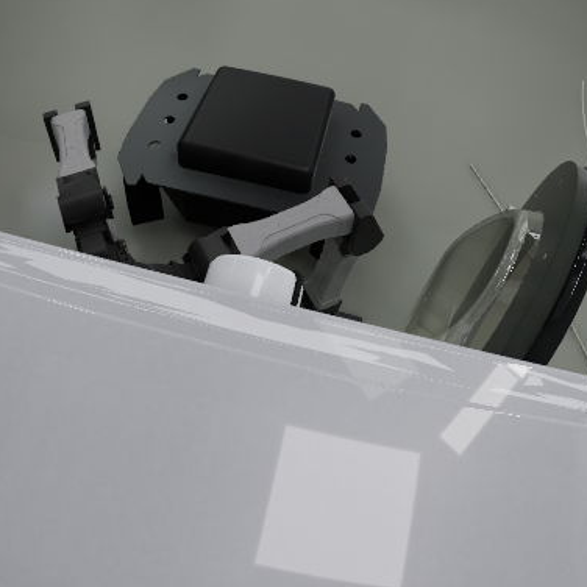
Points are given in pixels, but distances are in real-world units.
Kindly provide the distance between pixel (11, 548) and pixel (515, 172). Round it.
Answer:
Around 165 cm.
Along the viewing direction, how far away is pixel (313, 302)? Round it.
Answer:
Around 101 cm.
which one is more distant pixel (11, 548) or pixel (515, 172)
Answer:
Pixel (515, 172).
From where the camera is, is pixel (308, 75) the more distant one compared to pixel (64, 389)?
Answer:
Yep.
